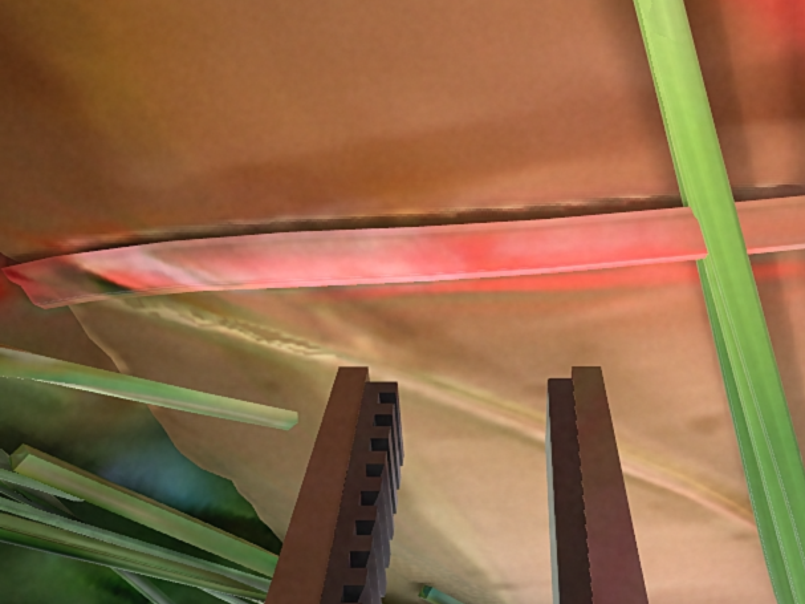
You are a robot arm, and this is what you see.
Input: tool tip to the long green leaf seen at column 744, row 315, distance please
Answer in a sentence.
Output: Right now, the long green leaf seen at column 744, row 315 is 67mm from the gripper tips.
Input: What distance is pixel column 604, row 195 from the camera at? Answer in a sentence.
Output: Pixel column 604, row 195 has a depth from the camera of 145mm.
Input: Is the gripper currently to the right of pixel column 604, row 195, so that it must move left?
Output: nope
